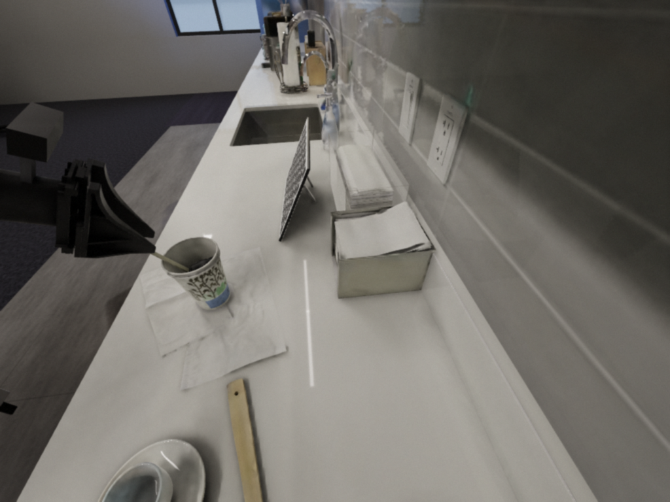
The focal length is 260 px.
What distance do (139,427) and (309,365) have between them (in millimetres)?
248

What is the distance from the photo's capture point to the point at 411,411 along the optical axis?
37.2 centimetres

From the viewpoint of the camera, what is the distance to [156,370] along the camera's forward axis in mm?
422

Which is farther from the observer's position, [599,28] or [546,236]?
[546,236]

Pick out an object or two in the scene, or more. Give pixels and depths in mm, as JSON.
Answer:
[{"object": "wooden spoon", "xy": [253, 485], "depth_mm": 313}, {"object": "white paper napkins", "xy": [171, 302], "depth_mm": 509}, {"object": "paper cup", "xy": [212, 279], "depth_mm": 446}, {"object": "paper napkin", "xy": [244, 282], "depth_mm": 549}, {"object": "napkin holder", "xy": [381, 278], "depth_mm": 485}]

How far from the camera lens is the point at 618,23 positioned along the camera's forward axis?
18.0 cm

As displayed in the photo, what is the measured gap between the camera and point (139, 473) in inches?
11.83

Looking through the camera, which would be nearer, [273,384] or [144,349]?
[273,384]

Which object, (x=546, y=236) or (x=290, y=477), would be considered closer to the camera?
(x=546, y=236)

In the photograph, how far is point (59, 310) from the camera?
60.07 inches

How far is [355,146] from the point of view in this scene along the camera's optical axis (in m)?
0.718

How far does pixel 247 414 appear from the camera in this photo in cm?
36.8

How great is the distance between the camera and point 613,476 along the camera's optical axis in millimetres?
215

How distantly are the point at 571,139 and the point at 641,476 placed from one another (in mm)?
266

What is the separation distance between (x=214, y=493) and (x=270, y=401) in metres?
0.112

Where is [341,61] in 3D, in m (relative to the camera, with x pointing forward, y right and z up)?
(1.253, 0.033, 0.912)

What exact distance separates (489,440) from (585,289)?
25.2 cm

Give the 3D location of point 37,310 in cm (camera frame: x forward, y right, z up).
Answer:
(152.9, -174.1, -35.1)
